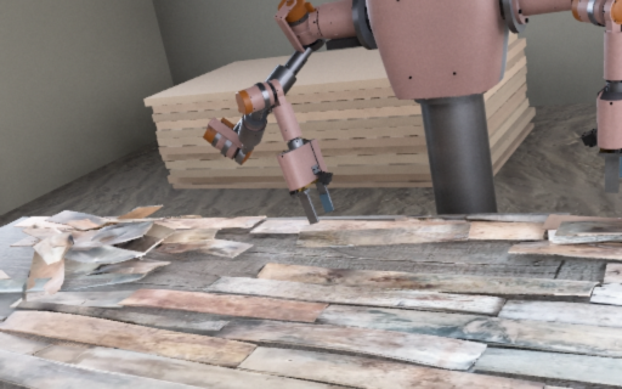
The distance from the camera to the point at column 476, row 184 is 6.2 feet.
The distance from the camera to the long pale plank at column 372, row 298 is 4.9 feet.
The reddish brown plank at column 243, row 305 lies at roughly 5.1 feet from the camera.
